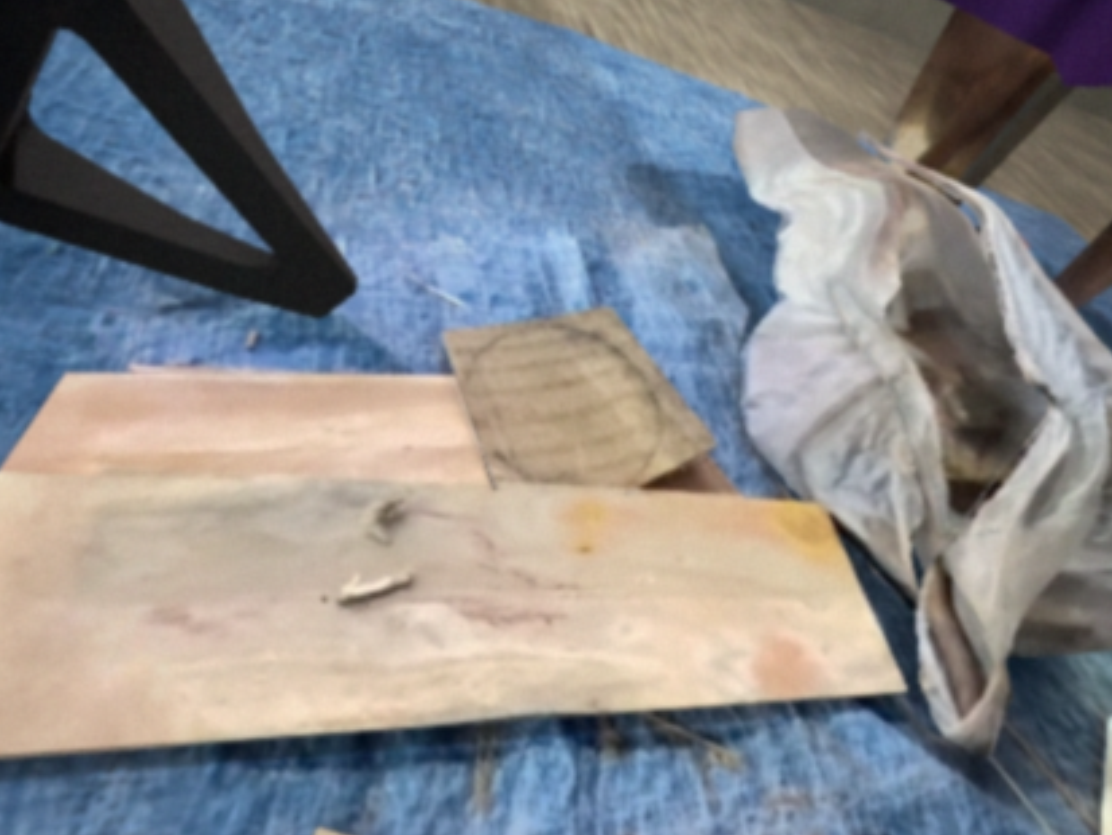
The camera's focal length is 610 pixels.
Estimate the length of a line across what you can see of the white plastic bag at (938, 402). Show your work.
Real size ~ 59.0 cm
Opposite edges: (746, 110), (1102, 651)
Apparent size = sqrt((1102 - 746)**2 + (651 - 110)**2) = 648 px
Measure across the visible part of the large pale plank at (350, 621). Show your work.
Real size ~ 14.1 cm
Opposite edges: (341, 484), (359, 732)
Apparent size = sqrt((359 - 341)**2 + (732 - 484)**2) = 249 px
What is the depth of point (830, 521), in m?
0.497
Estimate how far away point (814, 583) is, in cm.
45.7
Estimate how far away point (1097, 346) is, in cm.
40.7
